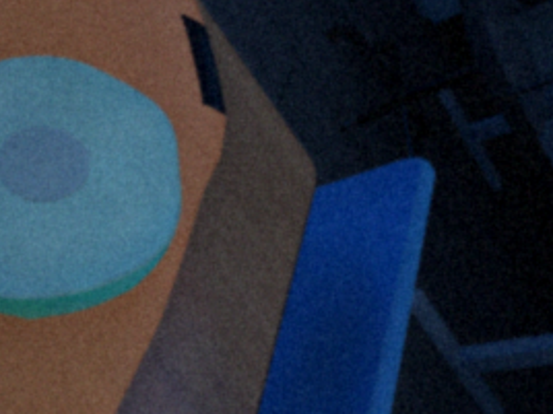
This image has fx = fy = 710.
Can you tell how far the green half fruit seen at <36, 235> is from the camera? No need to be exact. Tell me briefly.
Depth: 0.12 meters.
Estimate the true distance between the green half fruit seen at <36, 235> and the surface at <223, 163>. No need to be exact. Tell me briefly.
It's about 0.13 meters.
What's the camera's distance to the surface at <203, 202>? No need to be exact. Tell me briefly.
Around 0.23 meters.
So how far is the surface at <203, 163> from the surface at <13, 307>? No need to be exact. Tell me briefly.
Around 0.12 meters, point to point.
